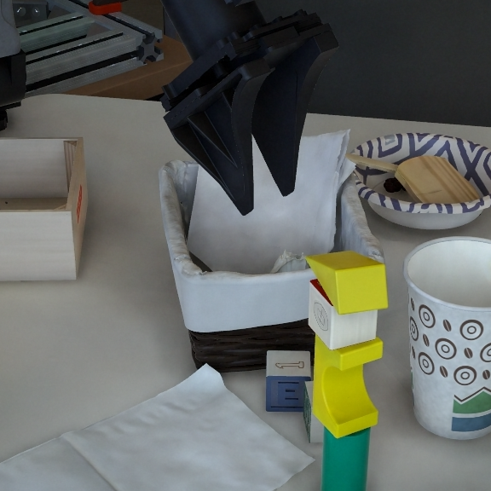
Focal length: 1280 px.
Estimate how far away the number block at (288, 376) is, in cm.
88.1
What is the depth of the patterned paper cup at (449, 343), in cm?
85.5
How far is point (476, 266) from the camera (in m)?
0.86
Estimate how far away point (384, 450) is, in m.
0.84
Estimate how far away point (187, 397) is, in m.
0.88
